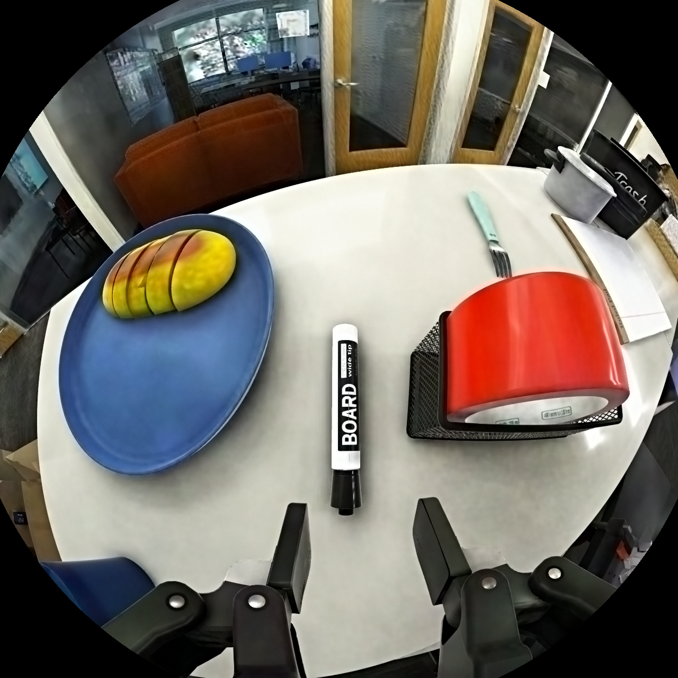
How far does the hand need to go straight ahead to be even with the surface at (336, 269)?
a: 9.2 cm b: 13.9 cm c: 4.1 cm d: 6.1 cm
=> b
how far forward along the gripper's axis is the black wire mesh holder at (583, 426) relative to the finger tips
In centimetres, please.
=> 1.3 cm
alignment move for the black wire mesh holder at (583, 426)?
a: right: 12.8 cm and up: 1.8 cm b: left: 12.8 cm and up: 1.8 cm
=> a
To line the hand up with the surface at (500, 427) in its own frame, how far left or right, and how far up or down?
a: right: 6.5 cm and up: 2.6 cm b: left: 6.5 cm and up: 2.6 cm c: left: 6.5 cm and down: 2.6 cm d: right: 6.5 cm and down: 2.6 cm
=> a
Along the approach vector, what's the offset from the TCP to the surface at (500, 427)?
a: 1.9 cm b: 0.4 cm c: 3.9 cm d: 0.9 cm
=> a
